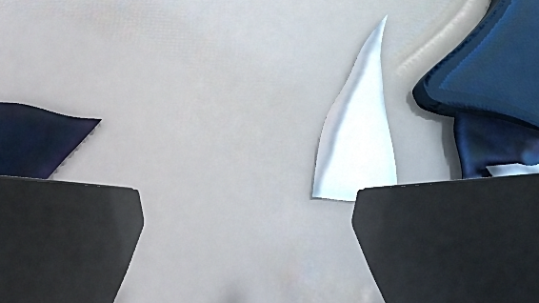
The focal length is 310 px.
* **the white triangular scrap near (x=358, y=140) separation from fingertips:** 122 mm
* **remaining gripper advance to point (x=483, y=30):** 137 mm
* **point (x=483, y=30) left-right relation to gripper:** Right
